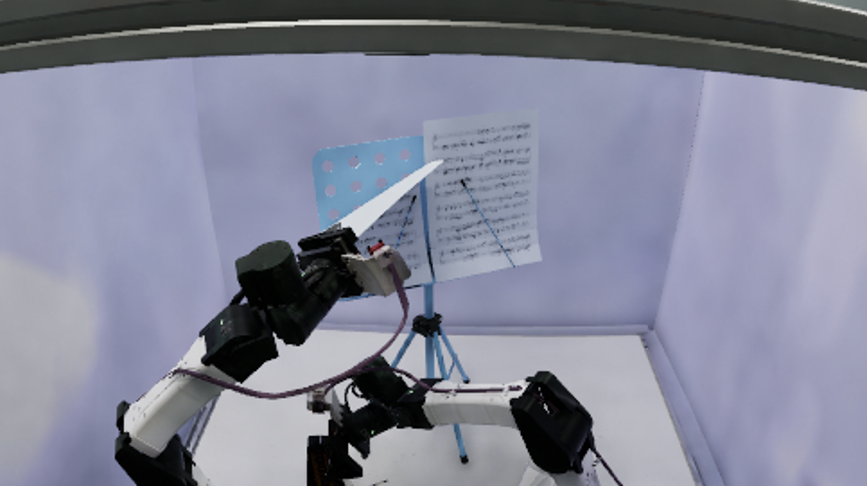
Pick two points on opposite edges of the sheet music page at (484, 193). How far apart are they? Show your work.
Real size ≈ 29.2 cm
Endpoints: (479, 114), (489, 272)
Size in pixels = √((489 - 479)² + (272 - 114)²) = 158 px
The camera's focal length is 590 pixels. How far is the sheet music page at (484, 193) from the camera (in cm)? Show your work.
Distance = focal length × real size / size in pixels = 590 × 29.2 / 158 = 109.0 cm
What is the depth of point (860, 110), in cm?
75.9
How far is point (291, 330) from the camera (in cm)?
64.4
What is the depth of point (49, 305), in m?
0.707
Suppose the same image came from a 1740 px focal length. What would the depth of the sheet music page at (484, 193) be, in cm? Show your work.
Distance = focal length × real size / size in pixels = 1740 × 29.2 / 158 = 321.6 cm
